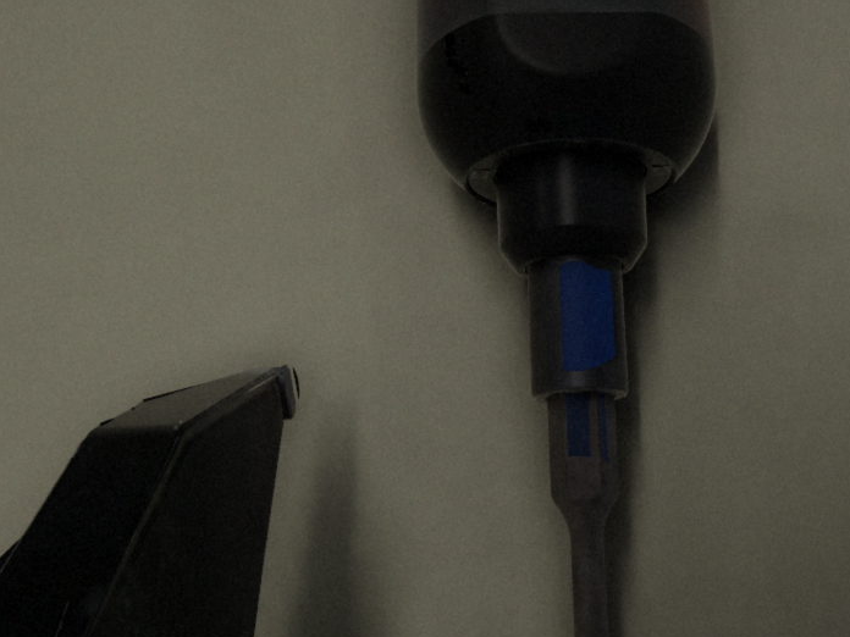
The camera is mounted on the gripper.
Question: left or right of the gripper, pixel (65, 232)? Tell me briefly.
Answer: Pixel (65, 232) lies to the gripper's left.

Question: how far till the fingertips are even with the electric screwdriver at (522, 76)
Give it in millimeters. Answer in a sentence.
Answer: Moving straight along its axis, the tool tip reaches the level of the electric screwdriver at (522, 76) after 9 mm.

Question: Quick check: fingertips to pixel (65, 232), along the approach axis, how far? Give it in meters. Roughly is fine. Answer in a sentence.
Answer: The approach depth from the fingertips to pixel (65, 232) is about 0.03 m.

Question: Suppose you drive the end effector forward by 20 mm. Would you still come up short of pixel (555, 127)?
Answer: No

